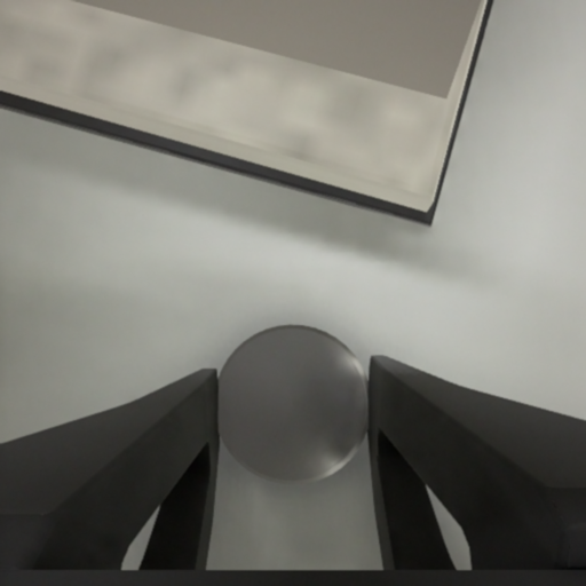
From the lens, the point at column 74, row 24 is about 13.3 centimeters away.
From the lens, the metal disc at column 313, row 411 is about 12.2 centimeters away.
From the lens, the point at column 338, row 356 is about 12.3 centimeters away.
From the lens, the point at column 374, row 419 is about 11.3 centimeters away.
